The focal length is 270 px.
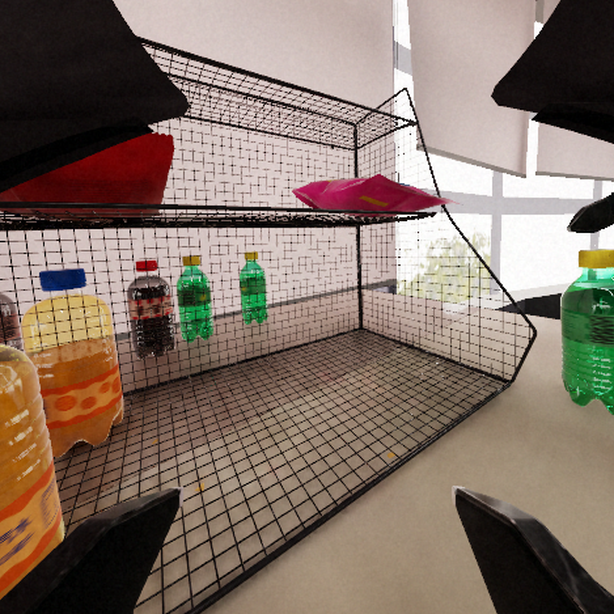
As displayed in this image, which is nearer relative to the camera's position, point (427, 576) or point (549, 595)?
point (549, 595)

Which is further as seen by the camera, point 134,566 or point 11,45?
point 134,566

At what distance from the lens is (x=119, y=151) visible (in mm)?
161

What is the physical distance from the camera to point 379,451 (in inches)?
9.83

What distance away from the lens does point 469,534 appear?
8.0 centimetres

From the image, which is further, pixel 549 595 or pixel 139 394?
pixel 139 394

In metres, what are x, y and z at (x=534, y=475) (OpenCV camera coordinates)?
(0.176, 0.122, 0.209)

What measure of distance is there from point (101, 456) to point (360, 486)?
0.734 feet

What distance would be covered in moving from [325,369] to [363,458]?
15.3 centimetres

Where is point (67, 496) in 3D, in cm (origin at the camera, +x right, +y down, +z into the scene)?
(-17.1, 13.2, 24.6)

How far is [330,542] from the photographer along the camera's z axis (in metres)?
0.188

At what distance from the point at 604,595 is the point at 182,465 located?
0.271m

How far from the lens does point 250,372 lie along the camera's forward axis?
1.343 feet

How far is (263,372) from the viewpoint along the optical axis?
0.406 metres

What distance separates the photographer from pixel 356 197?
28.8cm

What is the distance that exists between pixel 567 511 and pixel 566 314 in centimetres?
17.8

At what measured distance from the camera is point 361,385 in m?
0.350
